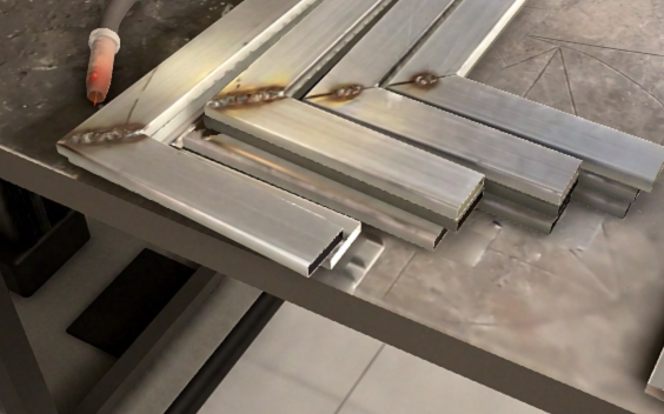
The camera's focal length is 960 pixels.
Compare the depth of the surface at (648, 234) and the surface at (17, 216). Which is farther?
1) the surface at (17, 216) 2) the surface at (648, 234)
1

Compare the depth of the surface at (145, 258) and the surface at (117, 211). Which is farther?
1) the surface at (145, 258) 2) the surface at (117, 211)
1

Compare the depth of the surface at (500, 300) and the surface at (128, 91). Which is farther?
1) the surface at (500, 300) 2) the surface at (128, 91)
2

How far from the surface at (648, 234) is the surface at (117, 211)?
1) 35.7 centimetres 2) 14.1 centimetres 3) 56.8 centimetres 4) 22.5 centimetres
1

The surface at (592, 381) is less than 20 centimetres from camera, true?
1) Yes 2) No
2

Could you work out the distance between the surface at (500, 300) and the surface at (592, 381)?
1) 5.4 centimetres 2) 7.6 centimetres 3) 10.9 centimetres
2

